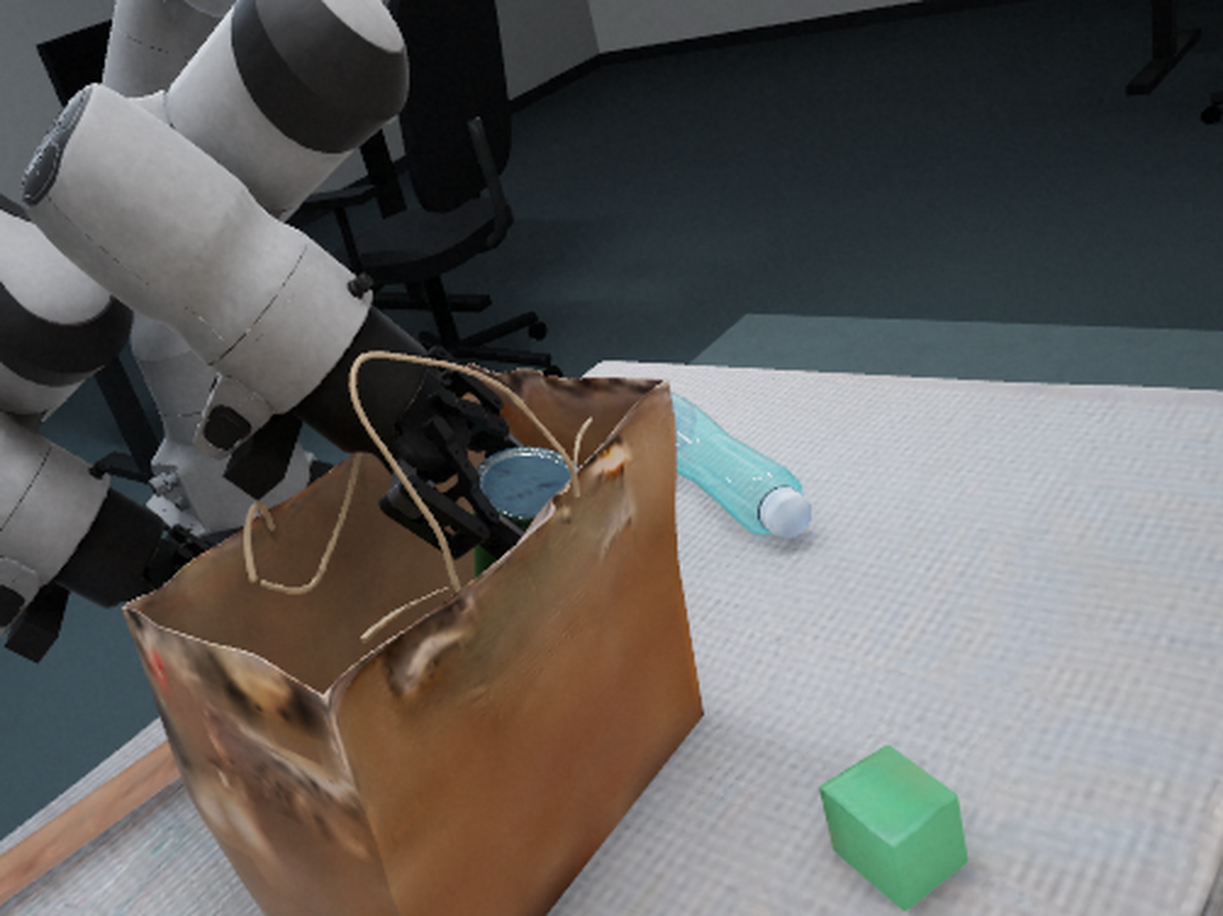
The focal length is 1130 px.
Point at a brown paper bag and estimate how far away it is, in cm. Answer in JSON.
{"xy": [525, 724], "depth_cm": 60.6}
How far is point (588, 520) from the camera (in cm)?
63.1
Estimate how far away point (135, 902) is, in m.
0.778
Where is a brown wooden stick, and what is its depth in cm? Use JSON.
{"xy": [86, 812], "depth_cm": 83.8}
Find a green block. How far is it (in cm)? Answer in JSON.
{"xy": [900, 846], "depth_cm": 58.6}
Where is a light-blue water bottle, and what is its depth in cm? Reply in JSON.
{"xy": [741, 481], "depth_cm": 92.2}
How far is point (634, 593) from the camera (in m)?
0.683
